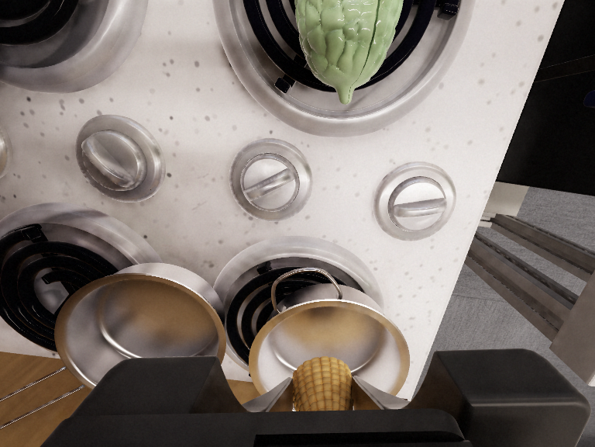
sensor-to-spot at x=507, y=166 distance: 33.3cm
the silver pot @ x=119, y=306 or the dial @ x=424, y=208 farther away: The silver pot
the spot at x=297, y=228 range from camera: 17.8cm
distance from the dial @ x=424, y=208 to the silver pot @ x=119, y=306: 20.5cm
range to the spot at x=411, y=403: 6.0cm
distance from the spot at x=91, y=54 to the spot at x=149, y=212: 8.9cm
